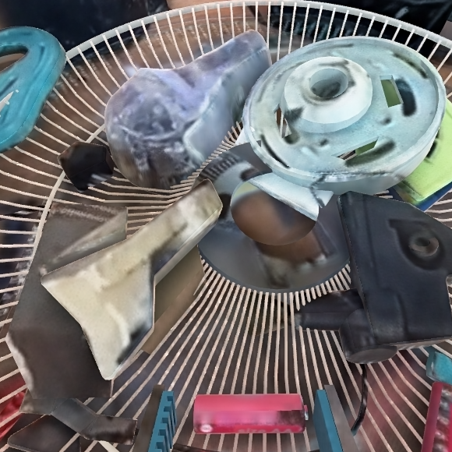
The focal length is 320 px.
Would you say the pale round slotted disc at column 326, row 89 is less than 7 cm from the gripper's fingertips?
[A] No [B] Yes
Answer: A
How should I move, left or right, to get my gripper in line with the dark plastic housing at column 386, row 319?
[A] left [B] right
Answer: B
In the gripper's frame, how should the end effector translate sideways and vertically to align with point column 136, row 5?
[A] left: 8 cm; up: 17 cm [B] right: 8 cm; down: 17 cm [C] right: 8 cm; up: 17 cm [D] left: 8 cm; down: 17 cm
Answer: A
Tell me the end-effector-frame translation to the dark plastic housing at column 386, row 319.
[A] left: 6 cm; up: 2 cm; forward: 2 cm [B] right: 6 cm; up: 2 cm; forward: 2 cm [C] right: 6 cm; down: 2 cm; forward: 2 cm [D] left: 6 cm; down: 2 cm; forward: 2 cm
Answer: B
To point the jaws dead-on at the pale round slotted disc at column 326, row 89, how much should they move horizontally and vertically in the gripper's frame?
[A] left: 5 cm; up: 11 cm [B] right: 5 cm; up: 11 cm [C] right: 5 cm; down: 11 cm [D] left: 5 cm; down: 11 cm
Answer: B
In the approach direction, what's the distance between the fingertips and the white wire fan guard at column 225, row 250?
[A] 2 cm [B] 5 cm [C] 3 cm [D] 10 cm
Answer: B
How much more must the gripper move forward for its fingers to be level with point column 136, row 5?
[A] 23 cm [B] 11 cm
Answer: A
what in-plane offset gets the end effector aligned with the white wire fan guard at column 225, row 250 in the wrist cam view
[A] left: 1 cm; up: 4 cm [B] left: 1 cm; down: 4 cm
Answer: A
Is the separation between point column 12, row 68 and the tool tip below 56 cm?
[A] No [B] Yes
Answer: B
